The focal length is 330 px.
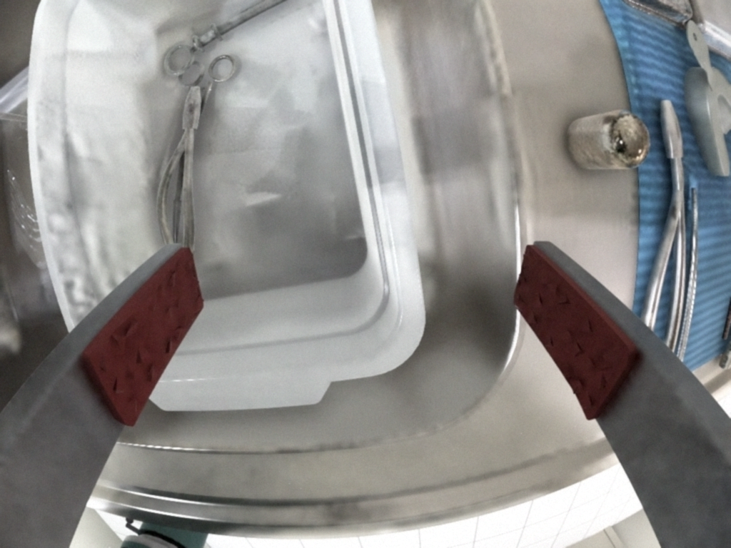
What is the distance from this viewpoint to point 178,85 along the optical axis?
8.49 inches

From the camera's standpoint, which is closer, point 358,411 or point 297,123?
point 358,411

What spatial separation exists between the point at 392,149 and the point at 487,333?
0.103 meters

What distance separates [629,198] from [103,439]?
19.9 cm

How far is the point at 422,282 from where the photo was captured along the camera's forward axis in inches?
9.97

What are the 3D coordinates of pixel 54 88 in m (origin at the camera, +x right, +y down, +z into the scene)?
(-0.200, -0.119, 0.123)

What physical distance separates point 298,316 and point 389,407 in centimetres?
7.6

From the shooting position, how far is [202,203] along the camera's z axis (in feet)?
0.794

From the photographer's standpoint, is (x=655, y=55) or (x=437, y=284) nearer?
(x=655, y=55)

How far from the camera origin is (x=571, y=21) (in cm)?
10.0

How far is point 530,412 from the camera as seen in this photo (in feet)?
0.487

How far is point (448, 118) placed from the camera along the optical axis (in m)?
0.172

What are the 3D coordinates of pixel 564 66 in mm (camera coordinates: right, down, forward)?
(86, -90, 107)

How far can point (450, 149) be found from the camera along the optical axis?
0.589 feet

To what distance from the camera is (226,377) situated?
152mm

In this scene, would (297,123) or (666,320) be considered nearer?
(666,320)

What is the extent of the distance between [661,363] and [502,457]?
0.156 metres

